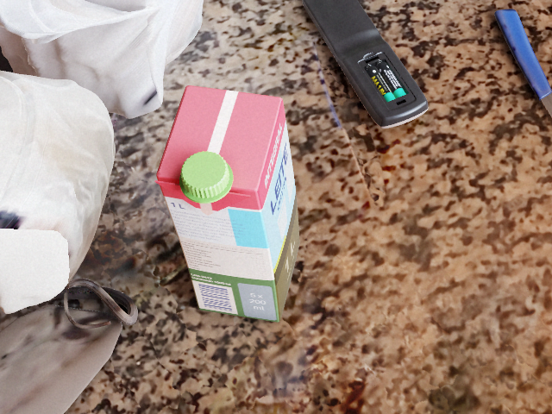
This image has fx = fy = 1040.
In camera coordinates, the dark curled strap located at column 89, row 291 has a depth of 0.876 m.
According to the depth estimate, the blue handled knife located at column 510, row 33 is 0.983 m from the camera.
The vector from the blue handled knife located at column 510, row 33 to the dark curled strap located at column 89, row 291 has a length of 0.459 m.
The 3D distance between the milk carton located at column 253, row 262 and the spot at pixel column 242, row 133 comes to 0.115 m.
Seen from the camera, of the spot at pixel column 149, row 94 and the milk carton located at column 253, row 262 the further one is the spot at pixel column 149, row 94.
